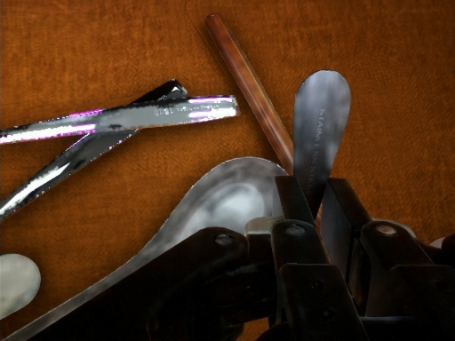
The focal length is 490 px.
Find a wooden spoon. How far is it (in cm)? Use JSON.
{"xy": [241, 75], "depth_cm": 25.4}
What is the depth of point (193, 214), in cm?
23.2
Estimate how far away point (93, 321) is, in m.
0.086
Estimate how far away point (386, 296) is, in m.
0.107
